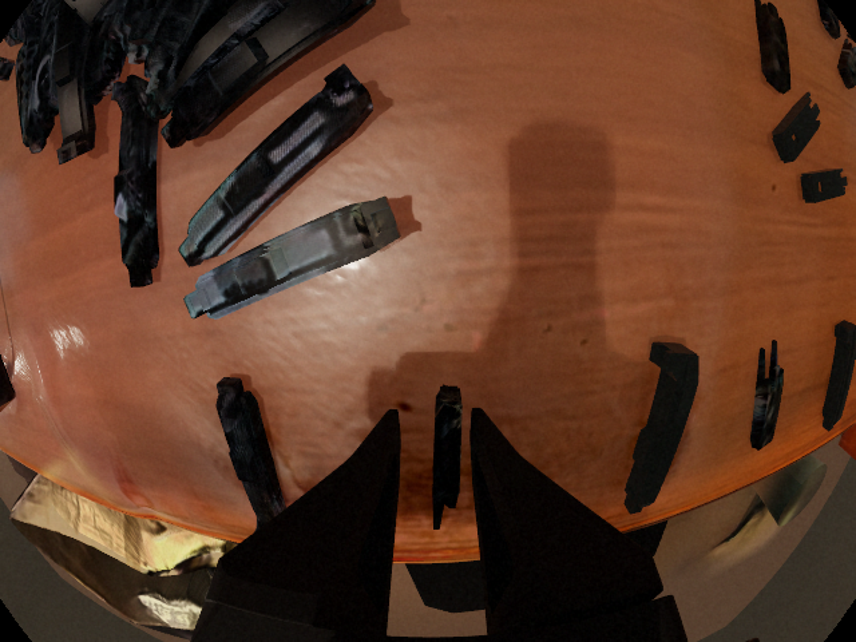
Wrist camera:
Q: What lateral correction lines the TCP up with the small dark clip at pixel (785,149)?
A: right 13.8 centimeters
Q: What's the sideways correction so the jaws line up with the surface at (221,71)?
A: left 5.9 centimeters
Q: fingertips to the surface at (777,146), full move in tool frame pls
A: right 13.7 centimeters, up 10.8 centimeters and forward 1.9 centimeters
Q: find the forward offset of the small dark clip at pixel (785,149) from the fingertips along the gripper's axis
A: approximately 1.5 centimeters
